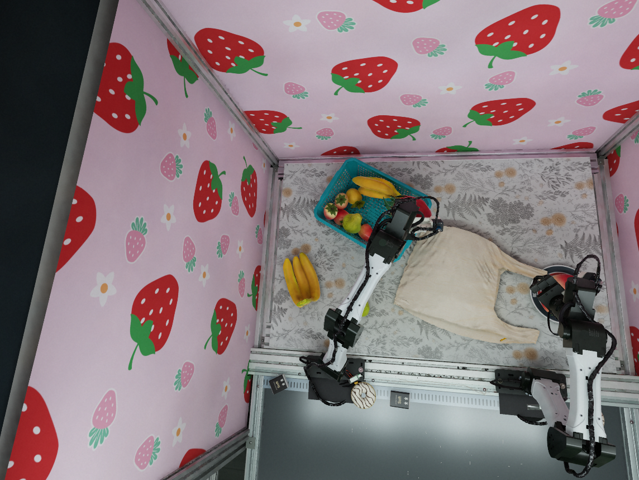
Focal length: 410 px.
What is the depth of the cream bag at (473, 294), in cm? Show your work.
Real size ≈ 32.5 cm
Endpoints: (459, 335), (493, 243)
Size in pixels = √((493 − 459)² + (335 − 243)²) = 98 px
Distance = focal length × real size / size in pixels = 410 × 32.5 / 98 = 136.0 cm
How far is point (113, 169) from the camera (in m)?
0.774
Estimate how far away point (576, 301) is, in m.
0.943
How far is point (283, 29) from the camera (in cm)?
95.5
